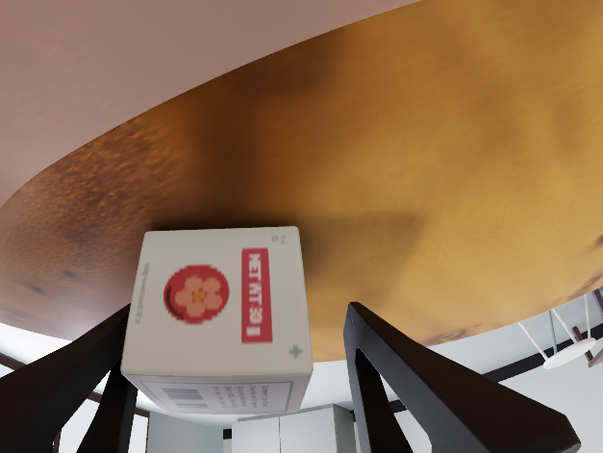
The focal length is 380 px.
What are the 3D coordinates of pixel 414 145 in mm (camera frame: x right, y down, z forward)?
(28, -19, 88)

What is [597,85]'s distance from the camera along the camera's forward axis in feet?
0.248

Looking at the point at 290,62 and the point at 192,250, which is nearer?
the point at 290,62

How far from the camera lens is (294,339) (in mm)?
83

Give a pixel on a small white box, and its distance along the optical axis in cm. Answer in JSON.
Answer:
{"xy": [191, 300], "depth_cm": 8.7}

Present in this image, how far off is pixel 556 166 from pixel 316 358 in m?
0.148

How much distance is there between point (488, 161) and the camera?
9.4 centimetres

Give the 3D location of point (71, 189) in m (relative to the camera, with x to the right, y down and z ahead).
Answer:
(-0.061, -0.010, 0.086)

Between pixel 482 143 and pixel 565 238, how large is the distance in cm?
8.0

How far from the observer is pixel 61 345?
4.987ft

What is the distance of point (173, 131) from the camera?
0.077m

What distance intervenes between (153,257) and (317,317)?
0.081 m

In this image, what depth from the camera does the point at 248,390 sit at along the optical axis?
0.279ft

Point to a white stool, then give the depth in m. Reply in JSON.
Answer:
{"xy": [583, 345], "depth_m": 1.299}

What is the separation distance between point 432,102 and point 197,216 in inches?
2.63

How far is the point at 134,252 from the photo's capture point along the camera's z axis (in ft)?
0.357

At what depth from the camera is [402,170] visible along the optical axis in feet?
0.309

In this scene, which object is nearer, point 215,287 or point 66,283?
point 215,287

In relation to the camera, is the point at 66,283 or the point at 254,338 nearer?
the point at 254,338
